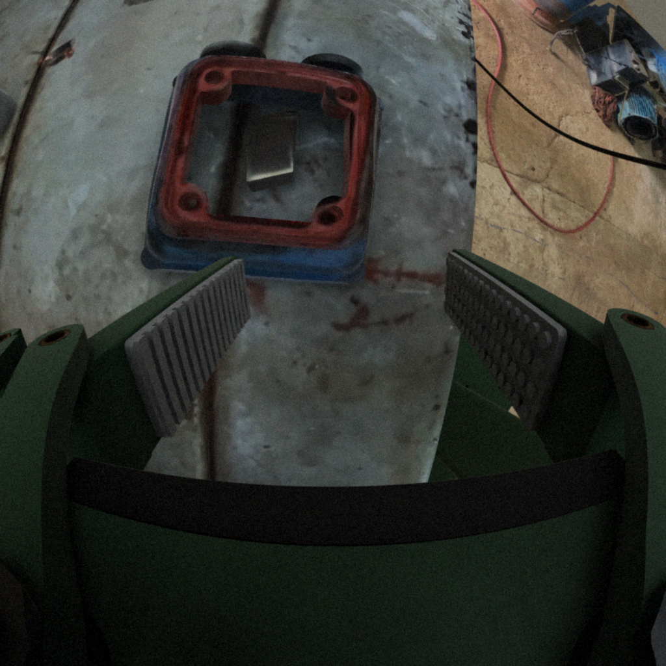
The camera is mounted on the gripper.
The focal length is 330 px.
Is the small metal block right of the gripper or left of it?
left
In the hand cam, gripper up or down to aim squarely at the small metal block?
up
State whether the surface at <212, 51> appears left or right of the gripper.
left
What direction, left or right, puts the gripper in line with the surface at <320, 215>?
left
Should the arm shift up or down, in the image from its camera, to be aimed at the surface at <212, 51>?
up
